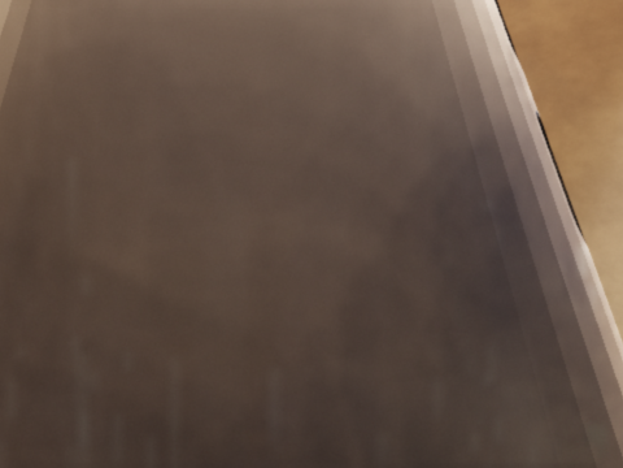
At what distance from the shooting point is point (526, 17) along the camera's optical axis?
216mm

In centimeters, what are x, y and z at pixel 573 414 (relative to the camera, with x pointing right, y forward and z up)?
(2.0, 4.7, -1.4)

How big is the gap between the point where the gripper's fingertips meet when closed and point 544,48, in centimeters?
16.1

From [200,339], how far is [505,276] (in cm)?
2.6

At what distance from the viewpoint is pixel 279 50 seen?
62mm

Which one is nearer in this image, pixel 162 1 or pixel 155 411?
pixel 155 411

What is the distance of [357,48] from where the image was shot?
0.209 ft

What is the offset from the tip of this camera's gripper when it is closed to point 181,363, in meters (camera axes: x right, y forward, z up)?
(0.000, -0.056, 0.012)

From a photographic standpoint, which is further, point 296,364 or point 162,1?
point 162,1

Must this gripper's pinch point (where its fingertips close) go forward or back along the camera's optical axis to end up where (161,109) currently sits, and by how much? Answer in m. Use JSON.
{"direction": "back", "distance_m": 0.042}

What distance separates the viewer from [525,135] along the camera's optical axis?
6.7 cm

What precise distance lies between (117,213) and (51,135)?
0.01m

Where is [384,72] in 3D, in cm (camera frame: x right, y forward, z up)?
(0.7, 6.2, 1.6)

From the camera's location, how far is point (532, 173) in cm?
6.3

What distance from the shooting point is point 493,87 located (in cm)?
6.8

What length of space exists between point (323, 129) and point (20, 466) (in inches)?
1.45

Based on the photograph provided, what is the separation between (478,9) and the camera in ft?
0.25

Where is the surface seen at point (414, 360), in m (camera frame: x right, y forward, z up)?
(0.008, 0.045, -0.009)

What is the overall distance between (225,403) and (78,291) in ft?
0.05

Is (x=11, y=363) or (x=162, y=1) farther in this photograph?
(x=162, y=1)

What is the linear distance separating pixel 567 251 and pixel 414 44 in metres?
0.03

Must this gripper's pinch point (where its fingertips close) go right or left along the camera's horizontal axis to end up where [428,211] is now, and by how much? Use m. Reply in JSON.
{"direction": "right", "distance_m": 0.020}

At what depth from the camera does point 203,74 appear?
60mm

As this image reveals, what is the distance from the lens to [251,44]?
6.3 cm

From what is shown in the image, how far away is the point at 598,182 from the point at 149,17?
0.15 m
